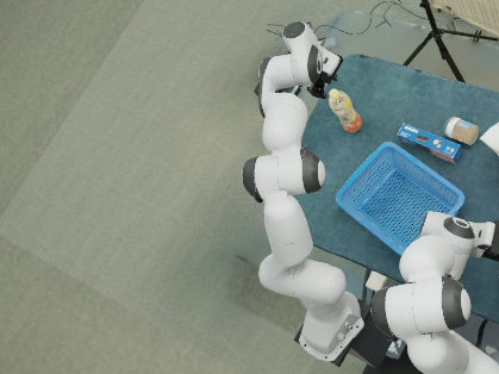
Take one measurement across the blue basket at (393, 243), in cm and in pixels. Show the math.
Real size ≈ 27.5 cm
Edge pixels: (372, 233), (427, 165)
Size in the image = sqrt((427 - 372)^2 + (233 - 165)^2) = 87 px
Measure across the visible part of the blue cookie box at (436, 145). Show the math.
Real size ≈ 22.3 cm
Edge pixels: (399, 130), (461, 155)
Size in the image = sqrt((461 - 399)^2 + (155 - 130)^2) = 67 px
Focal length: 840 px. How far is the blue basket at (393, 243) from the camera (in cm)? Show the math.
Depth = focal length * real size / size in the image = 840 * 27.5 / 87 = 265.5 cm
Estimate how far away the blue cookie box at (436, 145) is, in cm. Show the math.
Depth = focal length * real size / size in the image = 840 * 22.3 / 67 = 279.6 cm
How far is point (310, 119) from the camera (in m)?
2.994
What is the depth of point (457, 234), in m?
2.150
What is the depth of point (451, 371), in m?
1.881
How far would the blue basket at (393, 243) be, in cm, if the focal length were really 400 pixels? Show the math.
Depth = focal length * real size / size in the image = 400 * 27.5 / 87 = 126.4 cm
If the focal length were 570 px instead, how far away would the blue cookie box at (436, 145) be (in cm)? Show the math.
Depth = focal length * real size / size in the image = 570 * 22.3 / 67 = 189.7 cm
